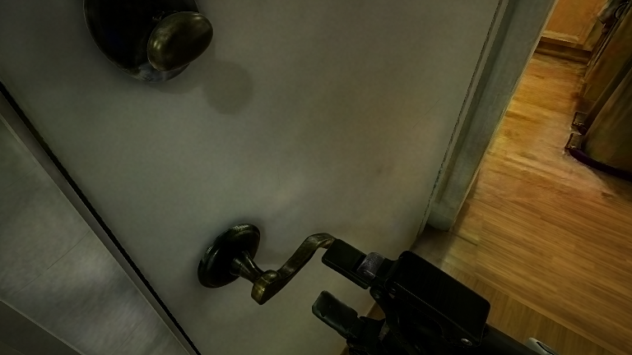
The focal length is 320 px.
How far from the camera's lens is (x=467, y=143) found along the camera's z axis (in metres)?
1.142

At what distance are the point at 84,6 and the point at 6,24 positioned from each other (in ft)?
0.089

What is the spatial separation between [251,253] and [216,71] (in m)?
0.166

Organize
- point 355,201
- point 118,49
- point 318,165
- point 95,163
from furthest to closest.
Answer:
point 355,201 > point 318,165 > point 95,163 > point 118,49

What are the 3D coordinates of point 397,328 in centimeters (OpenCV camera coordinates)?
(5.3, 9.8, 20.9)

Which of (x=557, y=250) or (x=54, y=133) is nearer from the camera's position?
(x=54, y=133)

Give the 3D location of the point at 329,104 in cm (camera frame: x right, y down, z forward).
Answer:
(1.4, -7.4, 33.1)

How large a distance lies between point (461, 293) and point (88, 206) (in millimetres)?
216

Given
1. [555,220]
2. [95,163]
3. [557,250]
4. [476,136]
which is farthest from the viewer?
[555,220]

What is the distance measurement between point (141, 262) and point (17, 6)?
0.512 ft

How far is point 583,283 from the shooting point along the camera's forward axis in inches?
49.87

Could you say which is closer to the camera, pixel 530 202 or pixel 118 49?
pixel 118 49

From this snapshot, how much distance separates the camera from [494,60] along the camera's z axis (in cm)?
94.5

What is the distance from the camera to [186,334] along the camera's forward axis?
29.7cm

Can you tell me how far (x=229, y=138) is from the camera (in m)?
0.235

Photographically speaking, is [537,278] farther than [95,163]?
Yes

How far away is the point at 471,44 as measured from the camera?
72.4 cm

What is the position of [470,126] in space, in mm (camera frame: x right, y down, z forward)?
(525, -175, 1101)

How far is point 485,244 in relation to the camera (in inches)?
55.05

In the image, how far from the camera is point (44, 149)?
146mm

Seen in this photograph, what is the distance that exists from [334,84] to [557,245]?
5.021 ft

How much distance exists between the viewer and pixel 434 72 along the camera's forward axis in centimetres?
58.7

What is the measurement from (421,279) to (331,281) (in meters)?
0.445
